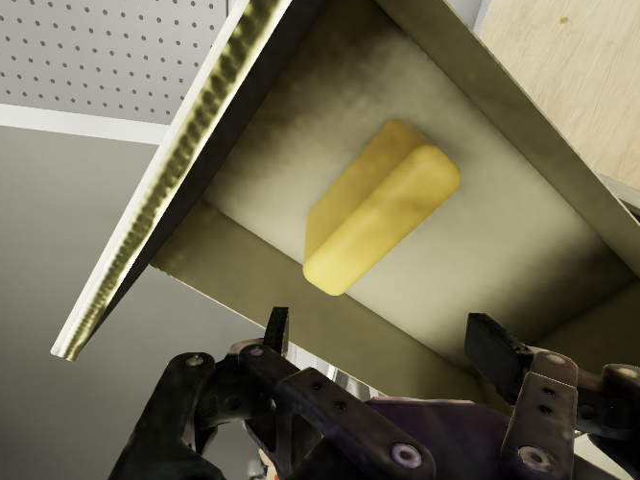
Query: Are the camera and the spot at x=383, y=411 separated by more than 6.3 inches?
Result: nope
Query: how much further is the spot at x=146, y=42 than the spot at x=583, y=164 from the cam
Report lengths in inches.
Result: by 7.9 inches
Query: is the spot at x=137, y=111 more distant from the lens than the spot at x=203, y=299
Result: nope
Query: I need to know which is nearer the camera, the spot at x=616, y=384 or the spot at x=95, y=231.
Result: The spot at x=616, y=384, I think.
